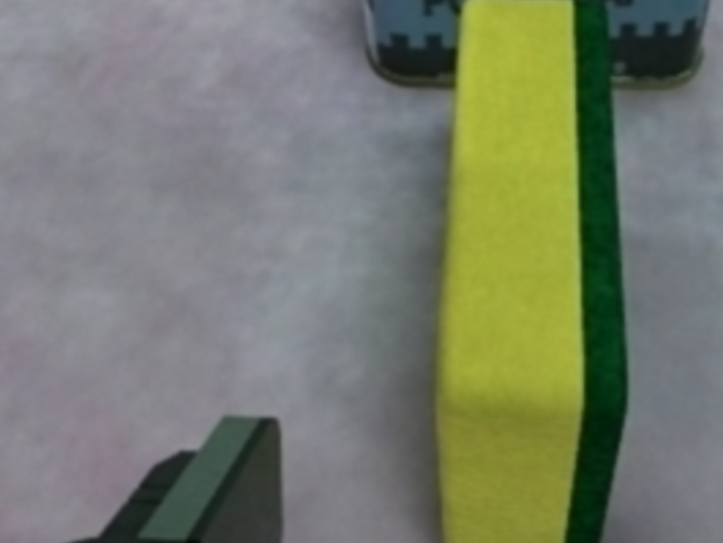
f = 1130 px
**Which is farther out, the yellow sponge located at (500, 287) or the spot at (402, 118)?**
the spot at (402, 118)

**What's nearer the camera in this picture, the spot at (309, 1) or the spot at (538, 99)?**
the spot at (538, 99)

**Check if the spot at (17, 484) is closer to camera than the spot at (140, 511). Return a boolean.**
false

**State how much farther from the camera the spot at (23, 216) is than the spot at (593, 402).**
11.9 cm

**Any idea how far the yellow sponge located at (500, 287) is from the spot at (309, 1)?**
17.3 cm

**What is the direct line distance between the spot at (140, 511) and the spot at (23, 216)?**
16.5 cm

